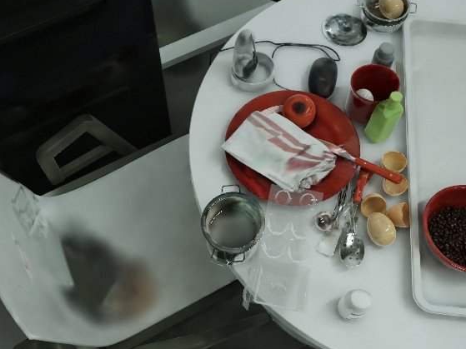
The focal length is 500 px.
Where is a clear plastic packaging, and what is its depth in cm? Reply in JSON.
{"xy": [278, 246], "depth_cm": 89.2}
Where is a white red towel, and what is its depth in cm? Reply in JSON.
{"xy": [284, 157], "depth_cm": 89.5}
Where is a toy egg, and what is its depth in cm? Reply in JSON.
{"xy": [386, 3], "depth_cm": 108.1}
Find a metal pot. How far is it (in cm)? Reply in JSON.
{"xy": [245, 225], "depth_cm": 85.9}
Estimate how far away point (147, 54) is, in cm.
131.8
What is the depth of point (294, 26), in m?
1.113
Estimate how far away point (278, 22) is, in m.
1.118
